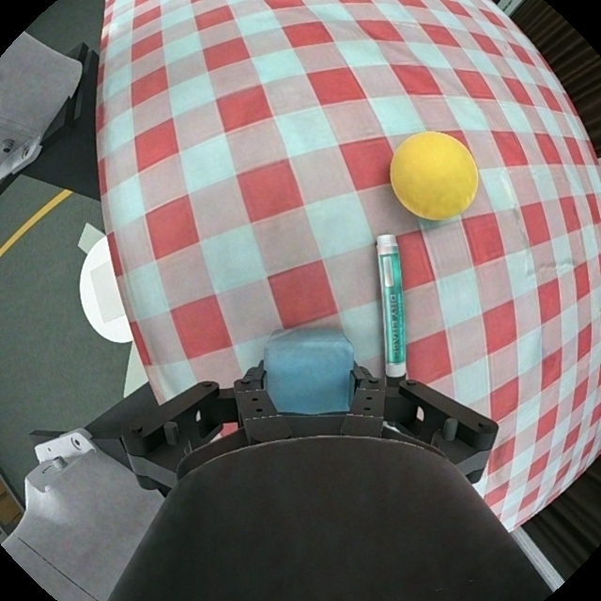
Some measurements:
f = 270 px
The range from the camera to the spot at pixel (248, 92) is 6.9in.
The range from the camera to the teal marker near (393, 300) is 6.8in.
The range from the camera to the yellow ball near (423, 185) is 5.3in.
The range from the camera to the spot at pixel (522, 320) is 7.6in.
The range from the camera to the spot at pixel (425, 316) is 7.5in.
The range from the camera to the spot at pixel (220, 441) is 3.0in.
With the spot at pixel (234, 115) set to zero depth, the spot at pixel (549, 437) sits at 1.2in.
